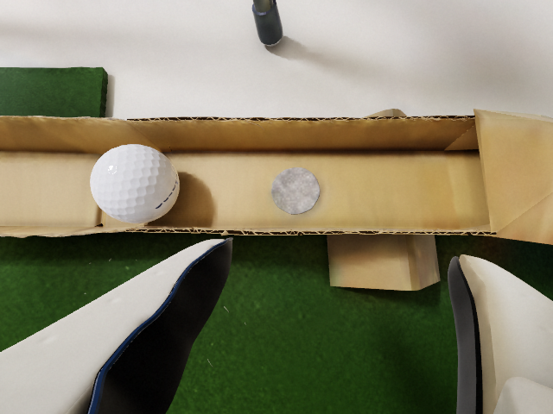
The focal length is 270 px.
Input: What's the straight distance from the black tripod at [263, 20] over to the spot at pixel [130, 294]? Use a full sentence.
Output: Measured in 3D, the distance from the black tripod at [263, 20] to the spot at pixel [130, 294] is 8.0 inches.
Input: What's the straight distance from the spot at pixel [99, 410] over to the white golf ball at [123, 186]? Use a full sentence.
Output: Measured in 3D, the distance from the spot at pixel [99, 410] to the white golf ball at [123, 186] is 4.6 inches.
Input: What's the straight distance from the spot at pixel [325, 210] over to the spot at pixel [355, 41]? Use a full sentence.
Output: Measured in 3D, the distance from the spot at pixel [325, 210] to the spot at pixel [355, 41] is 6.1 inches.
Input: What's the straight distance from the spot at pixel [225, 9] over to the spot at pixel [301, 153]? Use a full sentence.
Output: Measured in 3D, the distance from the spot at pixel [225, 9] to the spot at pixel [301, 153] is 5.9 inches.
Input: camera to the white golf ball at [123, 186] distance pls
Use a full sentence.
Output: Seen from the camera, the white golf ball at [123, 186] lies at a depth of 5.0 inches.
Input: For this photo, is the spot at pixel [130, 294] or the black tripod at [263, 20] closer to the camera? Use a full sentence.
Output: Checking the spot at pixel [130, 294] against the black tripod at [263, 20], the one with less depth is the spot at pixel [130, 294].
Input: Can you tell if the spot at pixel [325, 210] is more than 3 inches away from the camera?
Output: Yes
